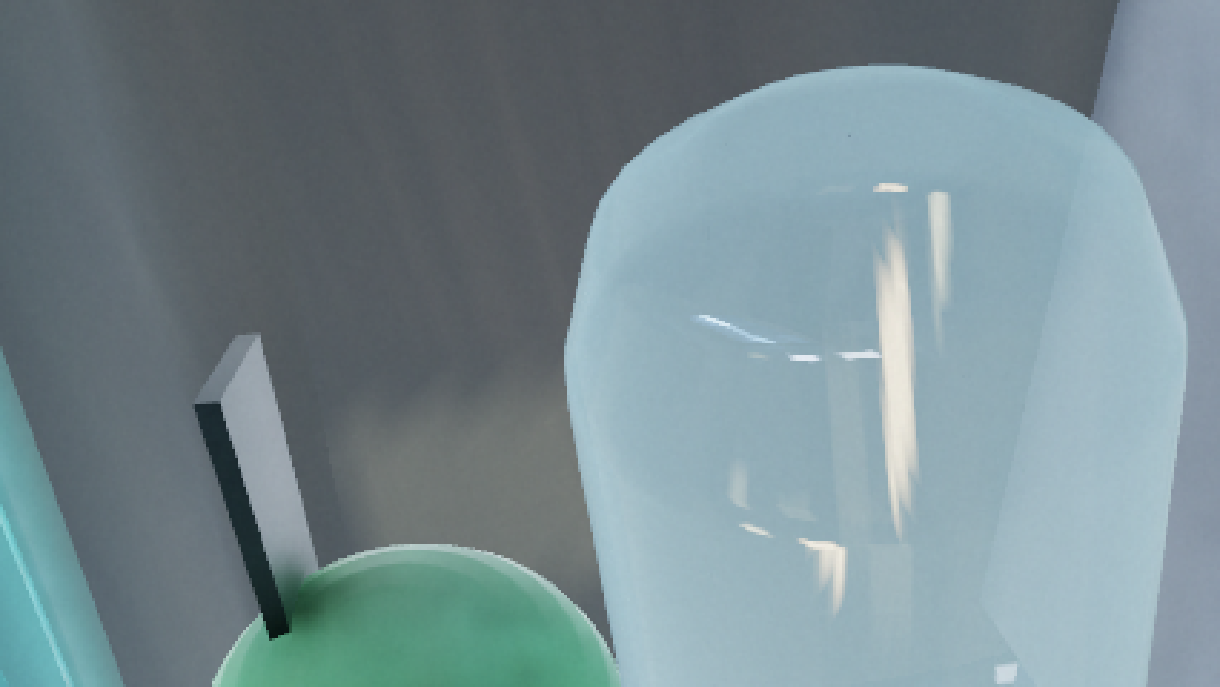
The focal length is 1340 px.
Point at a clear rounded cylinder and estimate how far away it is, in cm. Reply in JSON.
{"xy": [869, 287], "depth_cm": 7.9}
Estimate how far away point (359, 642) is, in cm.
11.4
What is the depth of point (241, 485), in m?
0.105
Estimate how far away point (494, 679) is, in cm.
11.2
